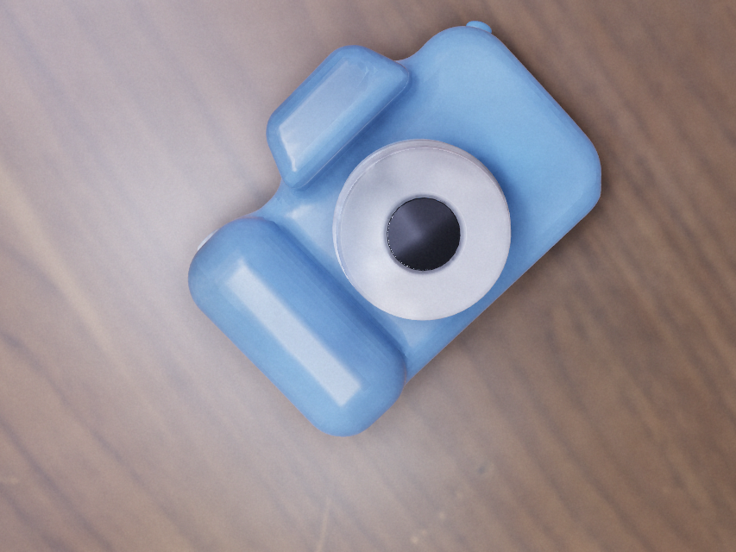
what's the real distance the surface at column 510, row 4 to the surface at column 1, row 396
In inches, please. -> 5.8
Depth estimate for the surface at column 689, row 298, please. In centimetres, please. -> 22.9
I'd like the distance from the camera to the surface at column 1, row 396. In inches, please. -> 9.2
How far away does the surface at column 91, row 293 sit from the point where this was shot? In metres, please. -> 0.230
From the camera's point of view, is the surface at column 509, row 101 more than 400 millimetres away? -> no
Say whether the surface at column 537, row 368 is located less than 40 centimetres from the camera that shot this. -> yes
